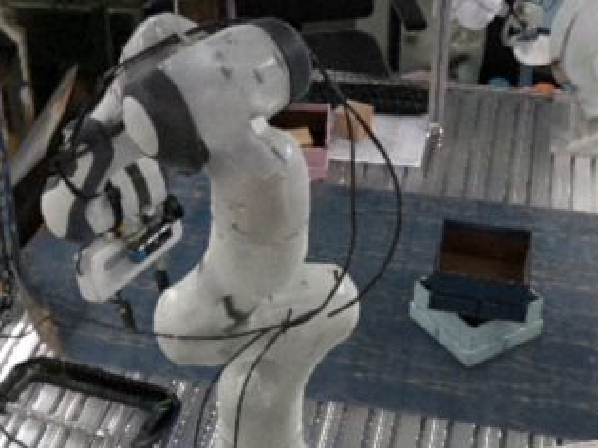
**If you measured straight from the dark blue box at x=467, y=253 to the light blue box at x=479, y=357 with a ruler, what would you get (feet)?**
Approximately 0.6 ft

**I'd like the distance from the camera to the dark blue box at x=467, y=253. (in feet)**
Approximately 6.7 ft

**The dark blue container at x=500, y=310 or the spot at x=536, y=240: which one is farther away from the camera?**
The spot at x=536, y=240

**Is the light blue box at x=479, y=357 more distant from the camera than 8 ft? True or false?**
False

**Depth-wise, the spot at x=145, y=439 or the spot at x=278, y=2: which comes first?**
The spot at x=145, y=439

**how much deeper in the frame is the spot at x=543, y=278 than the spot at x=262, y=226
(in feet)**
Approximately 2.7 ft

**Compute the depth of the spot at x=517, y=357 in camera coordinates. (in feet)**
Approximately 6.4 ft

